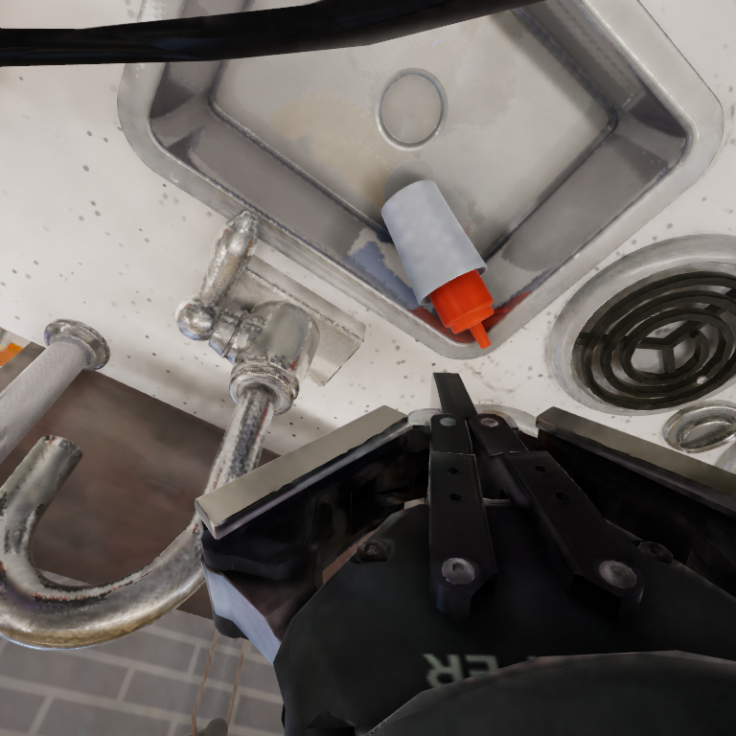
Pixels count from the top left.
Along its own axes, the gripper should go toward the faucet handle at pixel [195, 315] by 12cm to the left and 1cm up.
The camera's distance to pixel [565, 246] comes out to 26cm.
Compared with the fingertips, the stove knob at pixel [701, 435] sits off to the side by 21cm to the right.
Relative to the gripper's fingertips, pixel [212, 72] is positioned 12cm to the left, 13cm up and 14cm forward.
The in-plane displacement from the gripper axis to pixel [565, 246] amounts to 8cm to the right and 4cm up.
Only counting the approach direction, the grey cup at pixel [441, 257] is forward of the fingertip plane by 11cm.
